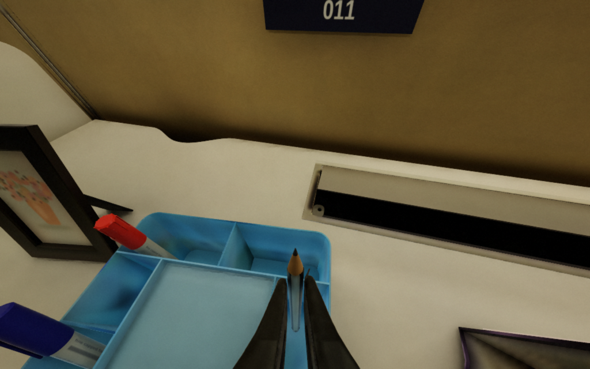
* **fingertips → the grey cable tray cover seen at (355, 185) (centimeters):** 24
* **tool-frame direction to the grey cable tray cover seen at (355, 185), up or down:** down
